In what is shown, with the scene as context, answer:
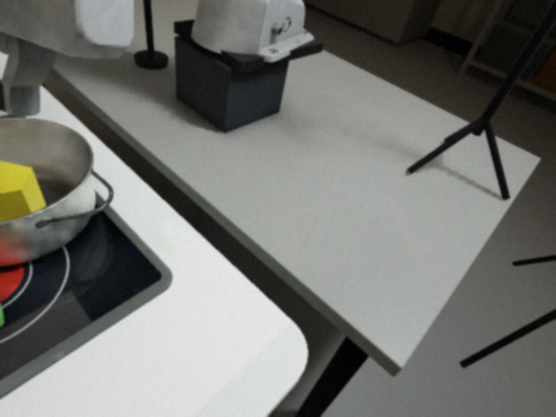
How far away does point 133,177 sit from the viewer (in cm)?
34.5

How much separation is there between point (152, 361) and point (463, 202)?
55.0 centimetres

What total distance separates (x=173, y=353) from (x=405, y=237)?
1.259 ft

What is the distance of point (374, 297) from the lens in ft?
1.428

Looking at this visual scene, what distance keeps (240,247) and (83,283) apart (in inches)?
30.10

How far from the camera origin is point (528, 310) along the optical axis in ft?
3.377

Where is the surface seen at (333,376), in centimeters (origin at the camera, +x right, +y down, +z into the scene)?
(8.2, 24.5, 52.5)

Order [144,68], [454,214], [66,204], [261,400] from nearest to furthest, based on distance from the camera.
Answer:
1. [261,400]
2. [66,204]
3. [454,214]
4. [144,68]

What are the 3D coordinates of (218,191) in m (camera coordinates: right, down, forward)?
(-0.086, -0.024, 0.521)

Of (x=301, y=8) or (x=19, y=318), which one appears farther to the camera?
(x=301, y=8)

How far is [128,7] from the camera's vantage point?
178mm

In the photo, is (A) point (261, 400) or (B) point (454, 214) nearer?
(A) point (261, 400)

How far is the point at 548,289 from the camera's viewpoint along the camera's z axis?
1101 mm

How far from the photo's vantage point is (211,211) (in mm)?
508

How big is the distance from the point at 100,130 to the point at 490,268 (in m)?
1.384

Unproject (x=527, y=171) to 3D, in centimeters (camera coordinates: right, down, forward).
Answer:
(49.3, -7.4, 71.3)

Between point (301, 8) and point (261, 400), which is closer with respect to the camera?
point (261, 400)

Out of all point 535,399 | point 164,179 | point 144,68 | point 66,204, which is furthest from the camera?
point 164,179

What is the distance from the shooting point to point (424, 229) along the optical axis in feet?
1.763

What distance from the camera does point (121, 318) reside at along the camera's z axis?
0.243 m

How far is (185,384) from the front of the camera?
0.222 m

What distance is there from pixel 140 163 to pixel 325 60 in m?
0.675

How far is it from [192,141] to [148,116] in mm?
102
